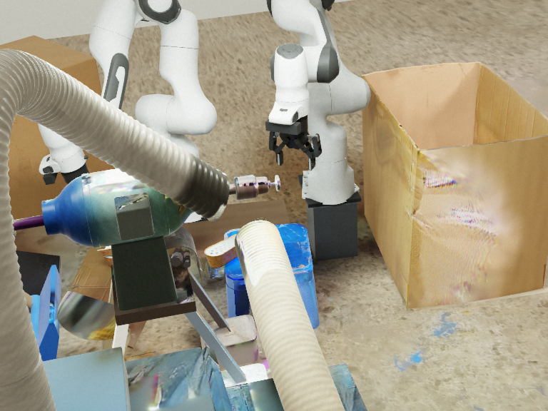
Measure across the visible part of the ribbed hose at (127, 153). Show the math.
True size ≈ 10.3 cm
Edge pixels: (119, 169), (144, 125)
Apparent size = √((144 − 119)² + (169 − 125)²) = 51 px
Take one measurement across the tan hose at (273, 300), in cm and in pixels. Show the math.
True size ≈ 10.5 cm
Edge pixels: (251, 309), (299, 292)
Apparent size = √((299 − 251)² + (309 − 292)²) = 51 px
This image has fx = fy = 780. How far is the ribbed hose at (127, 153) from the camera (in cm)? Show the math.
Distance = focal length × true size ÷ apparent size = 780 × 10.3 ÷ 51 = 157.5 cm
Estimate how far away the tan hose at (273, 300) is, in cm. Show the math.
Distance = focal length × true size ÷ apparent size = 780 × 10.5 ÷ 51 = 160.6 cm
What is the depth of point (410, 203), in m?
2.170
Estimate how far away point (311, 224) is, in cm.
255.0
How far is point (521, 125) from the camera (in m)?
2.370
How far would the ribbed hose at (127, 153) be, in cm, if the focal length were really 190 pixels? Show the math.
Distance = focal length × true size ÷ apparent size = 190 × 10.3 ÷ 51 = 38.4 cm
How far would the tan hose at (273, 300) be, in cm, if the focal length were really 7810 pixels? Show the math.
Distance = focal length × true size ÷ apparent size = 7810 × 10.5 ÷ 51 = 1607.9 cm
